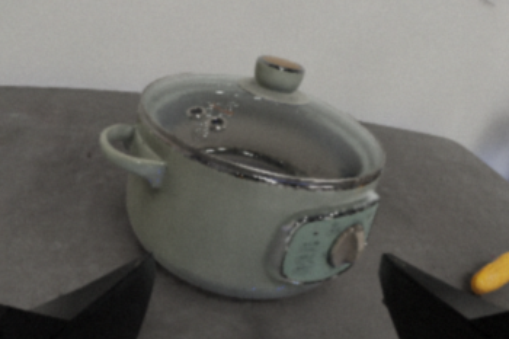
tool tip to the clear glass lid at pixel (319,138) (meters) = 0.159
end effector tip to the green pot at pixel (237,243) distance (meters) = 0.123
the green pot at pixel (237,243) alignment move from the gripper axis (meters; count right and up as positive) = -0.020, -0.049
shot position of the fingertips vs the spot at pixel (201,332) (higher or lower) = higher
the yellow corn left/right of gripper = right
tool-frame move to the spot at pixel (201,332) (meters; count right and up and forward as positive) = -0.053, -0.128, 0.101
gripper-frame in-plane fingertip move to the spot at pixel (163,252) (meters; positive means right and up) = -0.083, -0.068
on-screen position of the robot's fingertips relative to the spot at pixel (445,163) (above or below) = below
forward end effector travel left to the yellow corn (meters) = 0.200
